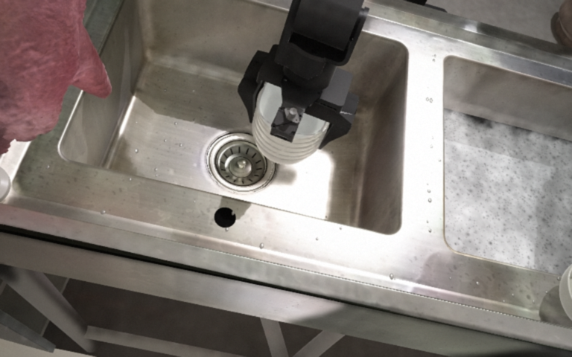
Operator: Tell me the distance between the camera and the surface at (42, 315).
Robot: 997 mm.
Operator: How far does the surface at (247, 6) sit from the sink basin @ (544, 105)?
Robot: 490 mm.
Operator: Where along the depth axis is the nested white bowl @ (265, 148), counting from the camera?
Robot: 607 mm.
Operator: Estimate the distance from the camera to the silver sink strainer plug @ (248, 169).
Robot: 799 mm.
